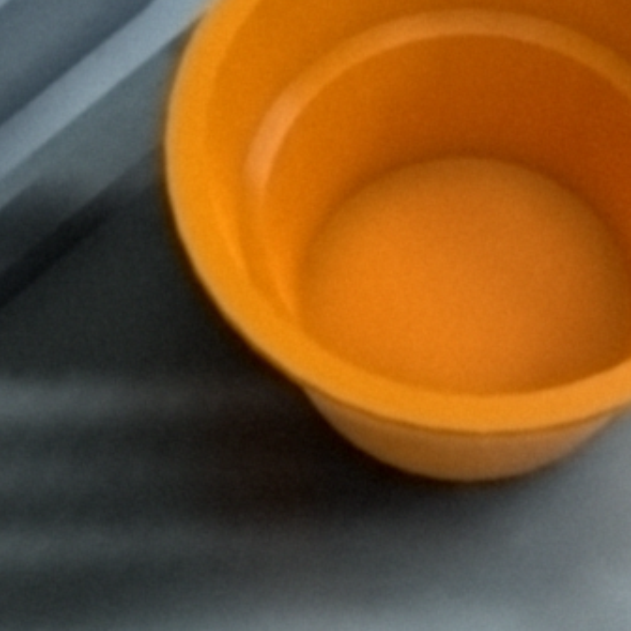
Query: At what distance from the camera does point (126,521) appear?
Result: approx. 0.611 metres
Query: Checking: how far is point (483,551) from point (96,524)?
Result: approx. 0.049 metres
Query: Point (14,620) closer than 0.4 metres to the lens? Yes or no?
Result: no
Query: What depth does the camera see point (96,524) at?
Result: approx. 0.611 metres
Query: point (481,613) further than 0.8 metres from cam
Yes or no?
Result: no
